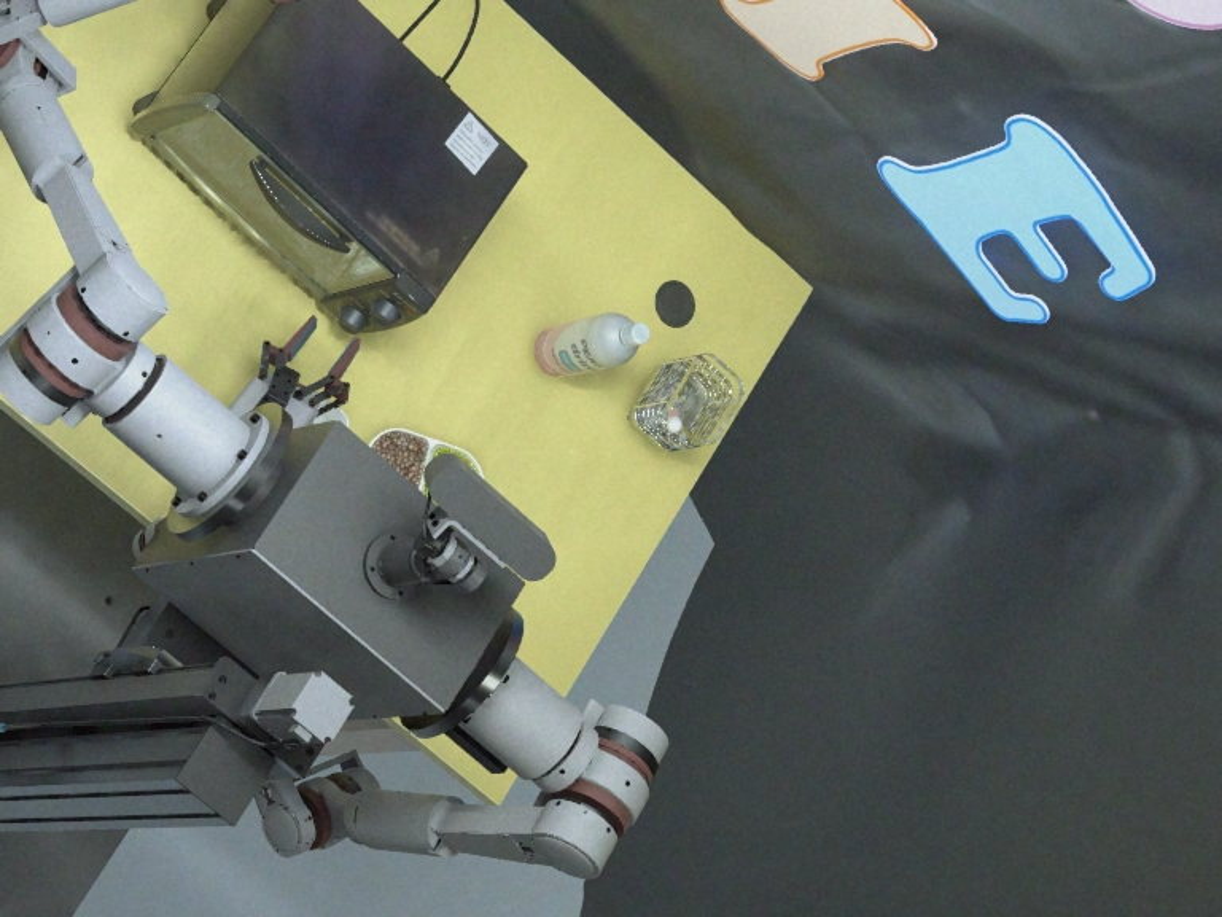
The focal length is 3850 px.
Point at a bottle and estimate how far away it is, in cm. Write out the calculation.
Position in the image: (557, 358)
Edges: (579, 318), (591, 372)
Size in the image = √((591 - 579)² + (372 - 318)²) = 55 px
Actual size ≈ 6.5 cm
Distance from the camera = focal length · actual size / size in the image = 3850 · 6.5 / 55 = 455.0 cm
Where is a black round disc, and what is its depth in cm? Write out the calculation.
Position in the image: (681, 306)
Edges: (675, 280), (675, 327)
Size in the image = 327 - 280 = 47 px
Actual size ≈ 5.9 cm
Distance from the camera = focal length · actual size / size in the image = 3850 · 5.9 / 47 = 483.3 cm
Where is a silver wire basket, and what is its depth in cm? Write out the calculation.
Position in the image: (654, 406)
Edges: (657, 450), (715, 355)
Size in the image = √((715 - 657)² + (450 - 355)²) = 111 px
Actual size ≈ 14.2 cm
Distance from the camera = focal length · actual size / size in the image = 3850 · 14.2 / 111 = 492.5 cm
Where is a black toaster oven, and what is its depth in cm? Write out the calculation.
Position in the image: (360, 167)
Edges: (205, 27), (459, 267)
Size in the image = √((459 - 205)² + (267 - 27)²) = 349 px
Actual size ≈ 39.6 cm
Distance from the camera = focal length · actual size / size in the image = 3850 · 39.6 / 349 = 436.8 cm
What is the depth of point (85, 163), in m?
3.876
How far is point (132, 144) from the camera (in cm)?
440.4
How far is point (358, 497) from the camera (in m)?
3.828
